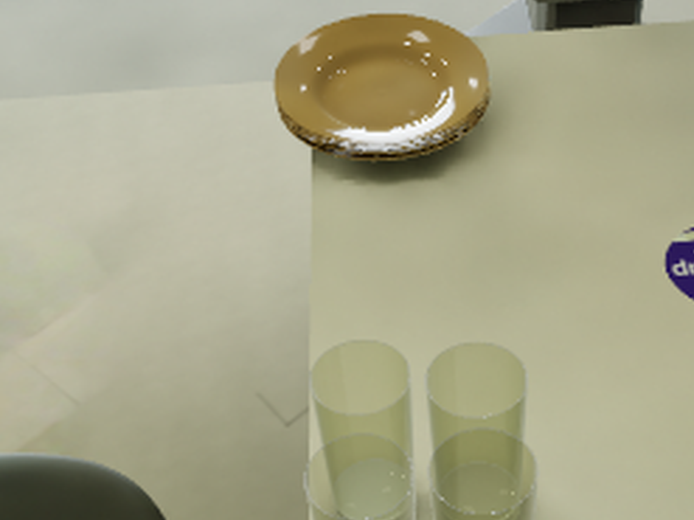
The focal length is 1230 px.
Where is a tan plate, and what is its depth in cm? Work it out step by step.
Position in the image: (439, 80)
Edges: (272, 80), (488, 80)
Apparent size = 488 - 272 = 216 px
Actual size ≈ 22.5 cm
Distance = focal length × actual size / apparent size = 1230 × 22.5 / 216 = 128.1 cm
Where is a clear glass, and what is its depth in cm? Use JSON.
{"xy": [349, 510], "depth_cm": 87.0}
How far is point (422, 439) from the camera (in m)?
1.001
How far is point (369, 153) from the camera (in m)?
1.214
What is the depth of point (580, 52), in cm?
138.1
